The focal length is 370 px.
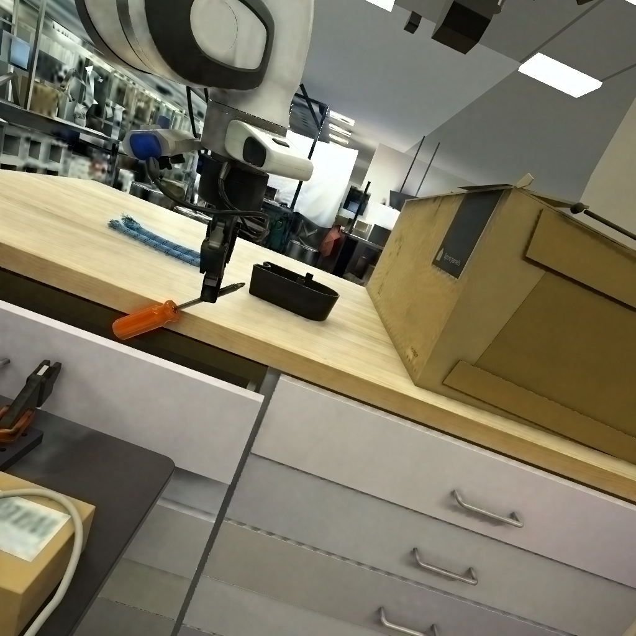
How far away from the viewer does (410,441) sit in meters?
0.566

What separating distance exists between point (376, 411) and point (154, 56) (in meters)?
0.493

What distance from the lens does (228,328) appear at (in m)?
0.534

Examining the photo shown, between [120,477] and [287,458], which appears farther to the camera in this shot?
[287,458]

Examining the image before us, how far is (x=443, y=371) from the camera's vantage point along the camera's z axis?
597mm

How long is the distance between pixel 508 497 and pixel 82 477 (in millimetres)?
598

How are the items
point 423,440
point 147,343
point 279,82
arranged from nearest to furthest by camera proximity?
point 279,82 → point 423,440 → point 147,343

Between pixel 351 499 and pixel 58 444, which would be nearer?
pixel 58 444

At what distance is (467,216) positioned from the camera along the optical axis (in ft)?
2.128

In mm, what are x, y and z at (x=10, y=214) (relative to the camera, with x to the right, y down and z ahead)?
(-523, -176, 626)

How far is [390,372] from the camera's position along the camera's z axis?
2.032 ft

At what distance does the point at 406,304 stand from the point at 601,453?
0.432 meters

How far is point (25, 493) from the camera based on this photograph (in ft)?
0.949

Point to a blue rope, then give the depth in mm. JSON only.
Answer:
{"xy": [137, 236], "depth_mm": 769}

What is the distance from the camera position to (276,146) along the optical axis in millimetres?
365

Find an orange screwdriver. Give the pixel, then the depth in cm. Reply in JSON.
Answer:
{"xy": [134, 326], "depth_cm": 49.2}

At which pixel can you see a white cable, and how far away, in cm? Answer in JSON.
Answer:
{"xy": [77, 518], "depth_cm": 28.6}

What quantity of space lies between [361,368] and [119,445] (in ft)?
1.134

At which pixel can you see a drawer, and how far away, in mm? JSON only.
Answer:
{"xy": [264, 553], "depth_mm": 644}

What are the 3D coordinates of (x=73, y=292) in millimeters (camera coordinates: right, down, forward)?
(-348, -36, 525)

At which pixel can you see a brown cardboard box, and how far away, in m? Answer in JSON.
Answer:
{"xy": [502, 277], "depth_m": 0.561}

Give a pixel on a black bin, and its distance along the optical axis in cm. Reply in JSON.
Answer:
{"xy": [304, 289], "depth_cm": 69.4}

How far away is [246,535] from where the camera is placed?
0.635 meters
